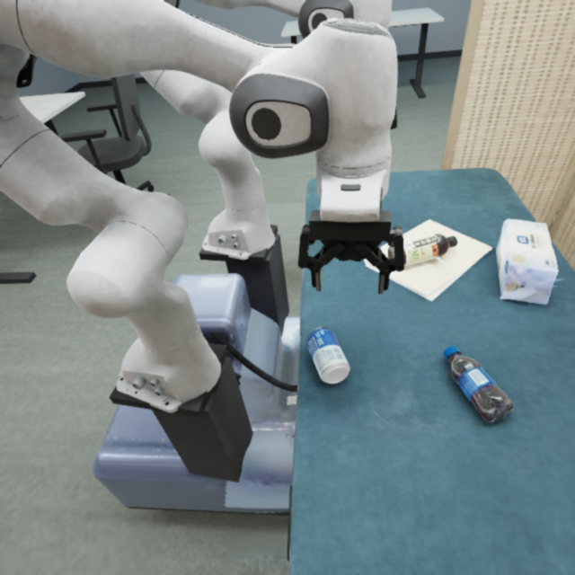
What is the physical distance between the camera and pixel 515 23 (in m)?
1.196

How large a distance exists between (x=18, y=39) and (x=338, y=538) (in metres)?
0.765

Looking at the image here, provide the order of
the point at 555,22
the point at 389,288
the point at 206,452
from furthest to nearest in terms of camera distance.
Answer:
1. the point at 555,22
2. the point at 389,288
3. the point at 206,452

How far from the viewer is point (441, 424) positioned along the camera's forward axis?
0.728m

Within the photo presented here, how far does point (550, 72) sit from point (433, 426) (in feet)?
4.115

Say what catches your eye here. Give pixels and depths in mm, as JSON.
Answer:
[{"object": "small soda bottle", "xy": [474, 377], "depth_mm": 731}, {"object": "white tissue pack", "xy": [536, 277], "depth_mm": 882}]

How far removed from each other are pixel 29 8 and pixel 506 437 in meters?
0.895

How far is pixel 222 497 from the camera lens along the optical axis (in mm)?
1128

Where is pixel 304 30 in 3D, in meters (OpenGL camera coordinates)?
(0.033, 0.507, -0.771)

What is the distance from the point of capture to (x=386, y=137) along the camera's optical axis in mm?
427

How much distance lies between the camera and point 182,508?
121.4 cm

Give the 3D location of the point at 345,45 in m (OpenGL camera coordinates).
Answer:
(0.054, 0.224, -0.361)

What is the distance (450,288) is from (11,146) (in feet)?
3.059

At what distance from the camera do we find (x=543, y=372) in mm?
790

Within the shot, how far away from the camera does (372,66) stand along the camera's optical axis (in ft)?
1.210

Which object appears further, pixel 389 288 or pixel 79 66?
pixel 389 288

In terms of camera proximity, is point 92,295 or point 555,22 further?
point 555,22

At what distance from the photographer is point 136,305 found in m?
0.569
